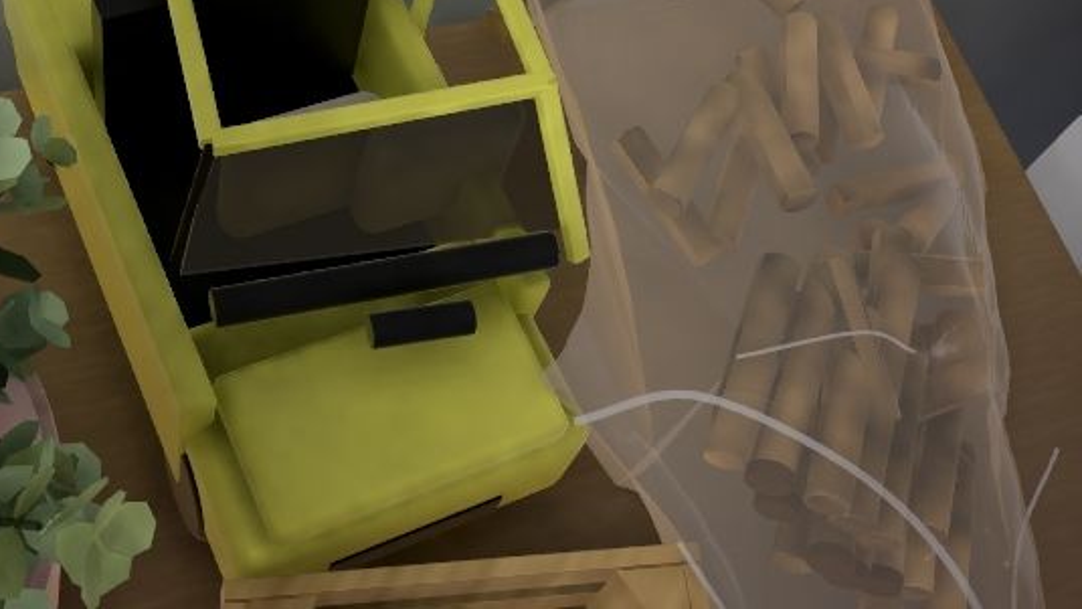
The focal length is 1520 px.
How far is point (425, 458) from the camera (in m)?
0.340
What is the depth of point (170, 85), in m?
0.382
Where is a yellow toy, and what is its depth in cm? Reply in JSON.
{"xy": [251, 45], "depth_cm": 38.2}
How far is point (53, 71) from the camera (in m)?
0.367
